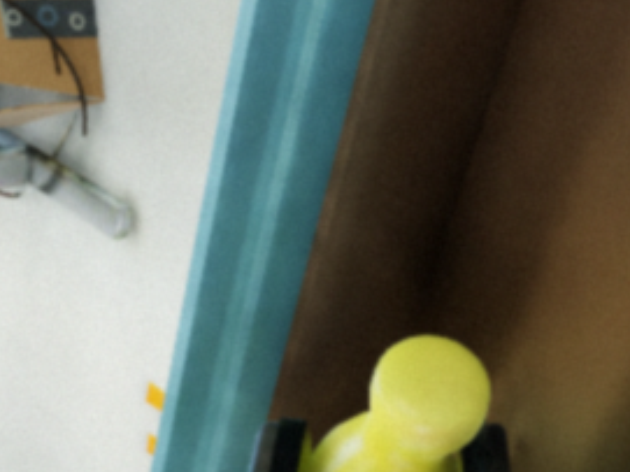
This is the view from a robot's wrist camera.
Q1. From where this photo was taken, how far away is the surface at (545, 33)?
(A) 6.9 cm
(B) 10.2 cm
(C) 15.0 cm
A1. C

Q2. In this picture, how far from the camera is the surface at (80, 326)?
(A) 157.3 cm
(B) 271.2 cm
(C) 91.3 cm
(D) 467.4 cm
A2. A

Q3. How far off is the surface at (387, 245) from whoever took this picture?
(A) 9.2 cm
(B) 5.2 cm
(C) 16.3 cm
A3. C

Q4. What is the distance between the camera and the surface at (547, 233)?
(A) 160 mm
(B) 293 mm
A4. A

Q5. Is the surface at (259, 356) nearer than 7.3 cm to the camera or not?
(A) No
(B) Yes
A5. A

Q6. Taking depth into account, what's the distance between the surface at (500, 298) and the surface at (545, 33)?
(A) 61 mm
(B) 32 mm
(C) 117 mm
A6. A

